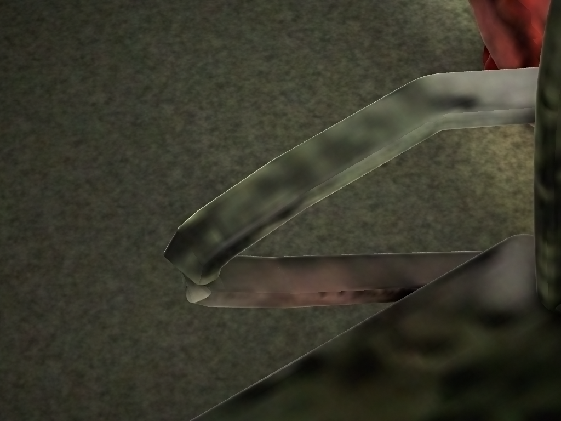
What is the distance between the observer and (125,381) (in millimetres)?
1657

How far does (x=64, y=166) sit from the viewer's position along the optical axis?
183.1 centimetres

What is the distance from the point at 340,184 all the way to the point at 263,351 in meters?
0.677

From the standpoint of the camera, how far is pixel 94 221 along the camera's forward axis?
178.2cm

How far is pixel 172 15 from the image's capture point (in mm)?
1960

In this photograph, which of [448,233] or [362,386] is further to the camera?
[448,233]

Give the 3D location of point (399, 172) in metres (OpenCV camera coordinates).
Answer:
(0.142, -0.045, 1.794)

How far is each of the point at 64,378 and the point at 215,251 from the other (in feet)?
2.318

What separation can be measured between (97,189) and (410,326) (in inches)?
29.47

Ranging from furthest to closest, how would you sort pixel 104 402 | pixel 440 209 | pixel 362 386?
1. pixel 440 209
2. pixel 104 402
3. pixel 362 386

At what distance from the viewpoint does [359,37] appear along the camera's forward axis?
1919 millimetres

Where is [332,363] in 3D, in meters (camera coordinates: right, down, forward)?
(0.039, 0.115, 1.126)

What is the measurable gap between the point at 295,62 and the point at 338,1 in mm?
116

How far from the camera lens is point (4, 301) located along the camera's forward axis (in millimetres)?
1726

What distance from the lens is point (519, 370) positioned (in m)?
1.113

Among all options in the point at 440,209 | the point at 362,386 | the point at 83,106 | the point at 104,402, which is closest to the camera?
the point at 362,386

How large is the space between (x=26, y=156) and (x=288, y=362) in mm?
439

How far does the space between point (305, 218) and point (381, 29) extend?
0.306 meters

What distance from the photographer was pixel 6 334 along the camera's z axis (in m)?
1.701

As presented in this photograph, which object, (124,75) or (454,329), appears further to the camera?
(124,75)

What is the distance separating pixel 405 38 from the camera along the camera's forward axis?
1.912m

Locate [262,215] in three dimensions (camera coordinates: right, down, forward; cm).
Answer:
(-1.2, 0.3, 100.5)

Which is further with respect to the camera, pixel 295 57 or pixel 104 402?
pixel 295 57
